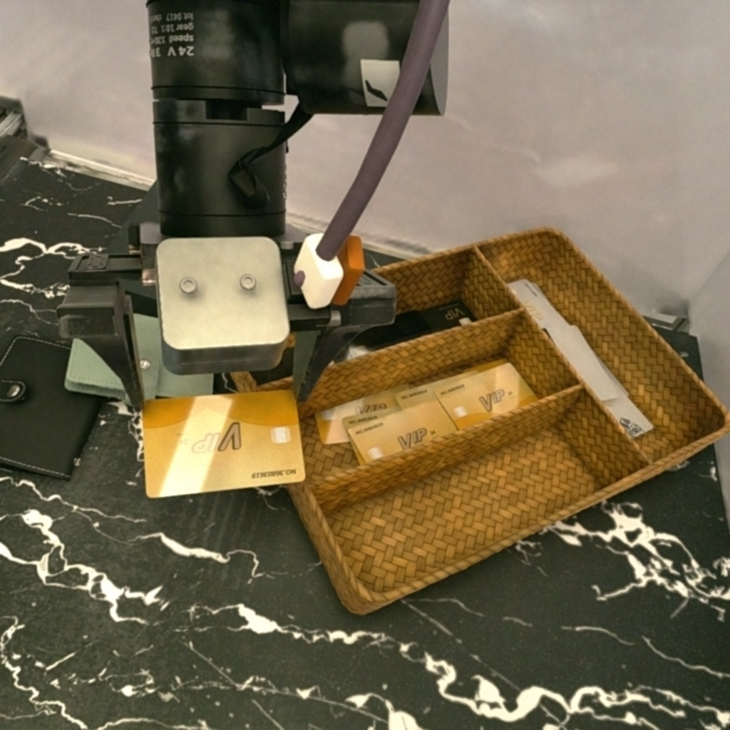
How much is the distance from the brown woven divided tray at 524,487 to pixel 414,644 in cm?
Answer: 15.7
Is it the gold card at 188,464 or pixel 196,339 that's closer to the camera?
Answer: pixel 196,339
Which sits further from the lens, the brown woven divided tray at 524,487 or pixel 452,674?
Answer: brown woven divided tray at 524,487
Roughly how far is pixel 452,674 from the gold card at 188,464 in the actual scene in cm?
Answer: 22.7
